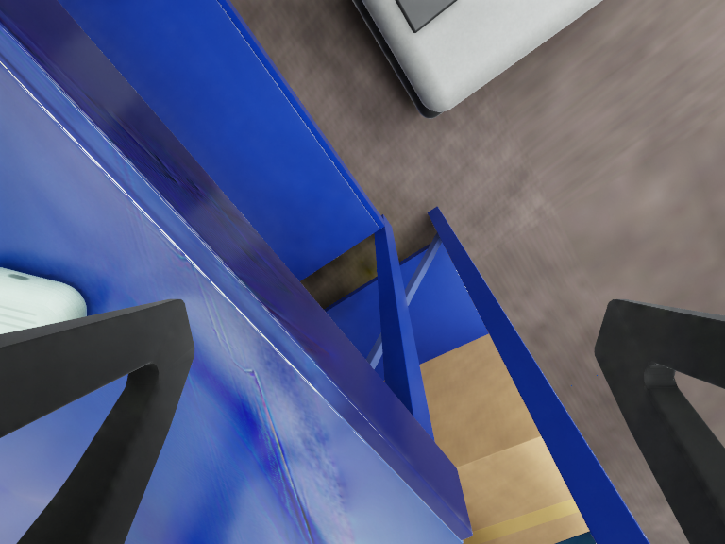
Say which is more distant from the camera: the surface at [674, 4] or the surface at [667, 432].
Answer: the surface at [674, 4]
the depth at the surface at [380, 525]?
Answer: around 11.5 inches
Seen from the camera, which is farther off, the surface at [7, 216] or the surface at [380, 139]?
Answer: the surface at [380, 139]
Taking the surface at [634, 380] as the closer one, how much farther is the surface at [581, 232]?
Answer: around 36.2 inches
